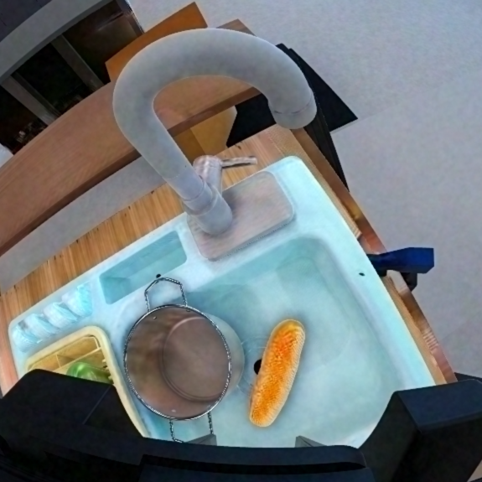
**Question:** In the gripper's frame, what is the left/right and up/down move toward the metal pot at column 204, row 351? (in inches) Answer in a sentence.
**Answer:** The gripper should go 2.1 inches to the left and 1.9 inches down.

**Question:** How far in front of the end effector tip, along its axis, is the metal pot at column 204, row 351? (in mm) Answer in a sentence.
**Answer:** In the gripper's forward direction, the gap from the tips to the metal pot at column 204, row 351 measures 153 millimeters.

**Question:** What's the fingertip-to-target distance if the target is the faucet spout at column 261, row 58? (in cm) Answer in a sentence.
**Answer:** The faucet spout at column 261, row 58 lies roughly 16.9 centimeters from the fingertips.

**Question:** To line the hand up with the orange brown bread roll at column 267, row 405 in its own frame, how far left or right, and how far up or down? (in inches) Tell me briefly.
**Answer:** Move 0.3 inches to the right and 2.7 inches down.

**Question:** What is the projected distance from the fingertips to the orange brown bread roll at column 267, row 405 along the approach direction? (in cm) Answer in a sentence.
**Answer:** Projected onto the approach axis, the distance from the fingertips to the orange brown bread roll at column 267, row 405 comes to 10.0 centimeters.

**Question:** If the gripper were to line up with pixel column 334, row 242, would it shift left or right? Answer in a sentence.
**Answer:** The side of the gripper that pixel column 334, row 242 is on is the right.

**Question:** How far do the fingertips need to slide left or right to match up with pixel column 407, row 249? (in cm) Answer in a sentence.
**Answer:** To line the gripper up with pixel column 407, row 249, it needs to move 13.9 centimeters to the right.

